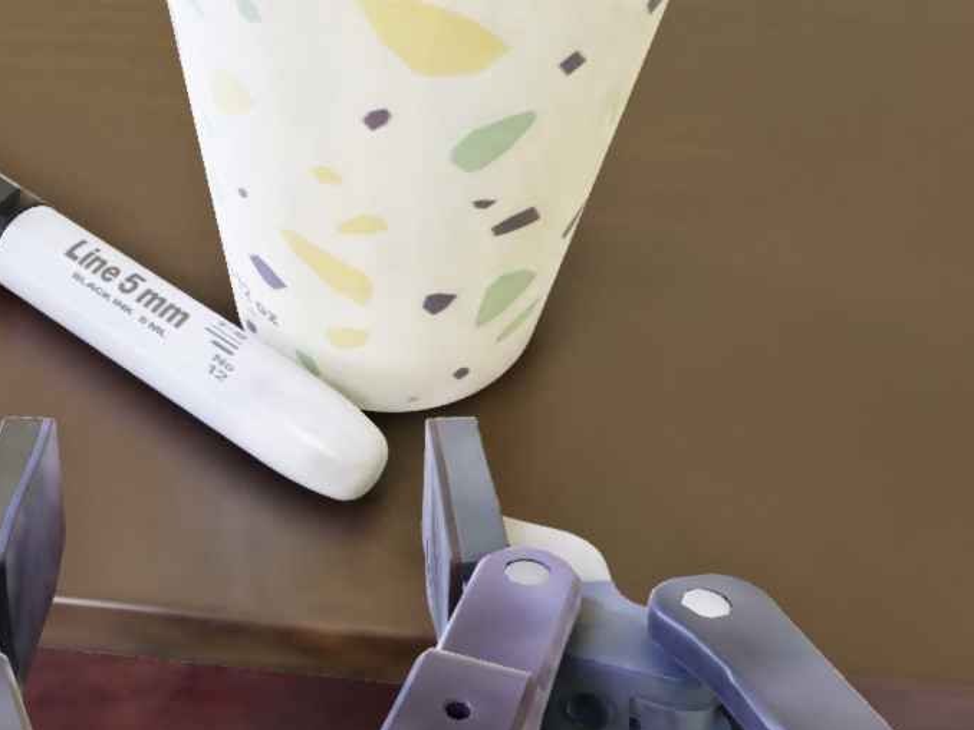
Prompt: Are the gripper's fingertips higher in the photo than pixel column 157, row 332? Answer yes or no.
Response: No.

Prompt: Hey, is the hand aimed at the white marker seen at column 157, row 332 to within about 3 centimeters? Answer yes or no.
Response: yes

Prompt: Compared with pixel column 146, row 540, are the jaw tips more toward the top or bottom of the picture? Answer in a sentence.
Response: The jaw tips are closer to the top edge than pixel column 146, row 540.

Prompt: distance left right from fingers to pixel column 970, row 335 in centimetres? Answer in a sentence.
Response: The off-center distance of pixel column 970, row 335 from the gripper centerline is 13.9 centimeters to the right.

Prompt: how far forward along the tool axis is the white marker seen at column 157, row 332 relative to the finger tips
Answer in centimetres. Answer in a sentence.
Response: Ignoring sideways offset, the white marker seen at column 157, row 332 is ahead of the fingertips along the gripper's axis by 4.8 centimeters.

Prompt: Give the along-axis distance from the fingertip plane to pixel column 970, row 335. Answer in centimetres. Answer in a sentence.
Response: The forward offset of pixel column 970, row 335 from the gripper's fingertips along the gripper's axis is 6.7 centimeters.

